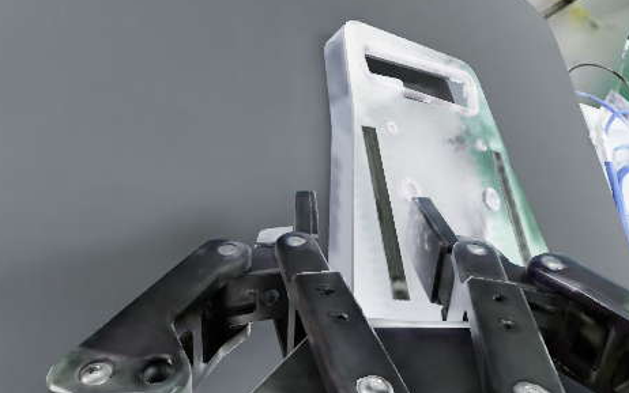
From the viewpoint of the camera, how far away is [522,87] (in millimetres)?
421

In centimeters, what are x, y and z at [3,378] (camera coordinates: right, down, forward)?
(-10.4, 6.1, 15.0)

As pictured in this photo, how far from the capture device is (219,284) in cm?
11.1

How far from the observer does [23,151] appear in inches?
6.82

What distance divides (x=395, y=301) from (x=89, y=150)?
0.156 m

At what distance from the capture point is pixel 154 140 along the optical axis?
8.10 inches

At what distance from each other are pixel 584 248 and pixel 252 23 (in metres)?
0.315

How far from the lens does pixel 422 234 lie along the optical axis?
15.4 centimetres

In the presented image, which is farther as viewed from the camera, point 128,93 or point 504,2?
point 504,2

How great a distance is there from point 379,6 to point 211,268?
11.45 inches

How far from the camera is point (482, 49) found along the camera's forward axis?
405 millimetres

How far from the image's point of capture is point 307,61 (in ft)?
0.913

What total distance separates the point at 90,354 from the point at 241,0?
23.4 cm

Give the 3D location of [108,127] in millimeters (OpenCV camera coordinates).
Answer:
(-92, -31, 196)

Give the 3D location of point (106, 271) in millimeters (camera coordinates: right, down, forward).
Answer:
(-82, 29, 178)

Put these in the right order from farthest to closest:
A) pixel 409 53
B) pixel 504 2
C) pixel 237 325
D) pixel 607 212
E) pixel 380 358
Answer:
pixel 504 2, pixel 607 212, pixel 409 53, pixel 237 325, pixel 380 358

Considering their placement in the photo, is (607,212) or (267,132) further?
(607,212)

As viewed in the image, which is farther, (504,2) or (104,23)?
(504,2)

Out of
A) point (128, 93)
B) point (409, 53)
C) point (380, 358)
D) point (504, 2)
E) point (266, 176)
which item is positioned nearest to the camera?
point (380, 358)

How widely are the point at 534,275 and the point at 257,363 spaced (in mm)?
124

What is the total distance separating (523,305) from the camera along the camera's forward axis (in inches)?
3.92

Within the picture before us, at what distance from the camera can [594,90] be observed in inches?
58.09

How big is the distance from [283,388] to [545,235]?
1.078ft
